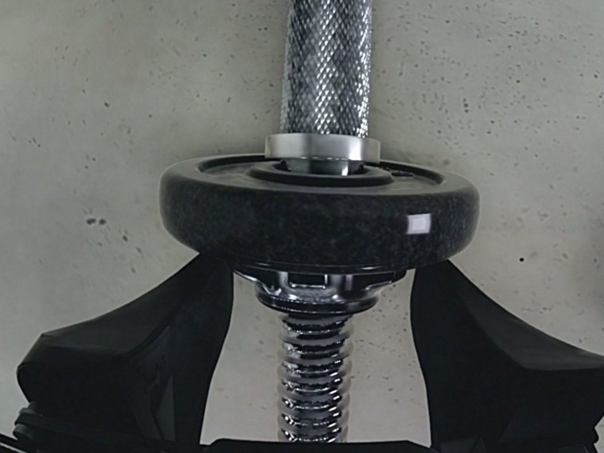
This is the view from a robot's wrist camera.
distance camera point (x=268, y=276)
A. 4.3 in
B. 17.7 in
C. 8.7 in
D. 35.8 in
A
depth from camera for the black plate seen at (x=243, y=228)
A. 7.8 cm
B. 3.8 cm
A
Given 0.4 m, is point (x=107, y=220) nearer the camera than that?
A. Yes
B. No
A
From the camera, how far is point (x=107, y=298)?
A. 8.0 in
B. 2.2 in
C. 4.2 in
A
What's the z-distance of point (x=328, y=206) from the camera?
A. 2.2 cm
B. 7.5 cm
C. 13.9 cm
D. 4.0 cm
B
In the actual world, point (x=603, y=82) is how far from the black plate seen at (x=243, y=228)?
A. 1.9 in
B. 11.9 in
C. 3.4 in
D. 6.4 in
D
